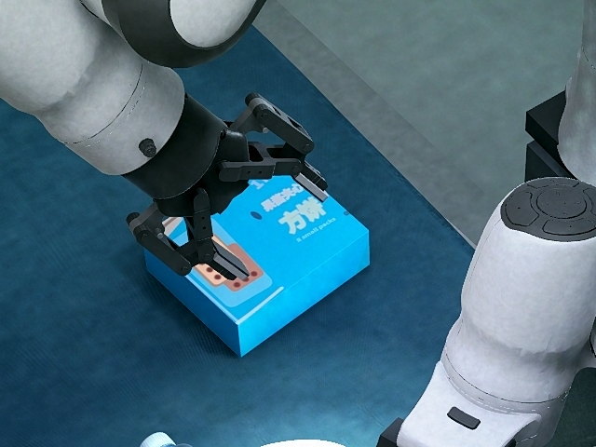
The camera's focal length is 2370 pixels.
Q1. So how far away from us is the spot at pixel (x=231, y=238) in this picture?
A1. 2.19m

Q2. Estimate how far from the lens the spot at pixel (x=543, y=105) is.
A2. 2.32m

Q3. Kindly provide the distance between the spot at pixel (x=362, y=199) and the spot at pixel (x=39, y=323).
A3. 0.33m

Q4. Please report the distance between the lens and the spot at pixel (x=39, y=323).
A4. 2.21m

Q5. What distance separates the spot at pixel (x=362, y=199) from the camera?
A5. 2.28m

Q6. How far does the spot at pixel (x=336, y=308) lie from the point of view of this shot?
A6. 2.20m

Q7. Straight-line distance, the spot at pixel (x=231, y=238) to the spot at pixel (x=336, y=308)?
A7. 0.12m

